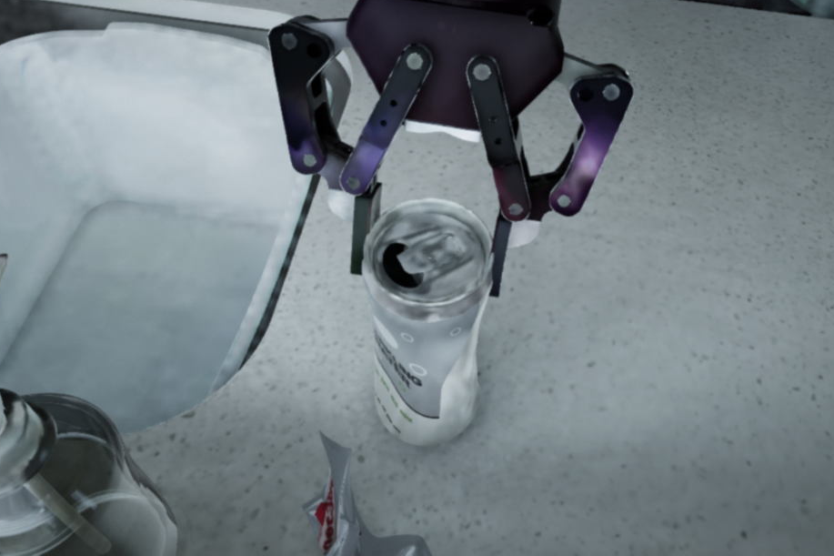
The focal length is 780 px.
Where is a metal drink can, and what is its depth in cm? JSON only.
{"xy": [436, 400], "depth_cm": 36.7}
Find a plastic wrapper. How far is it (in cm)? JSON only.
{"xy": [329, 521], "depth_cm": 35.7}
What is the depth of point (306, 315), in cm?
49.1
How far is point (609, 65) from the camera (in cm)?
30.7
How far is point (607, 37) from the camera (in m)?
0.697
